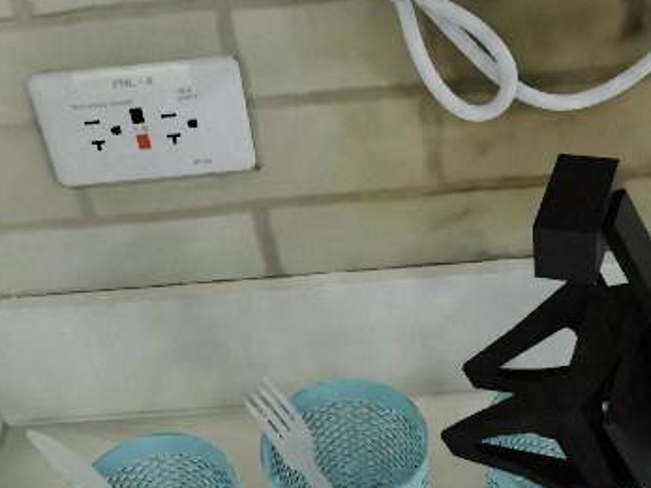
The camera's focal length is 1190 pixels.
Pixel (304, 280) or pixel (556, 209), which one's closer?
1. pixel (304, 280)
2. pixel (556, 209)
2
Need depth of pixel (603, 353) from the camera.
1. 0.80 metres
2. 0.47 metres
2
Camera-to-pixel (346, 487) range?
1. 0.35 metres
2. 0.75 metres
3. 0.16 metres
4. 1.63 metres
2
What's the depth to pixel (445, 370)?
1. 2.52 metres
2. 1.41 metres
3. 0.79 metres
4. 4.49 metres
3
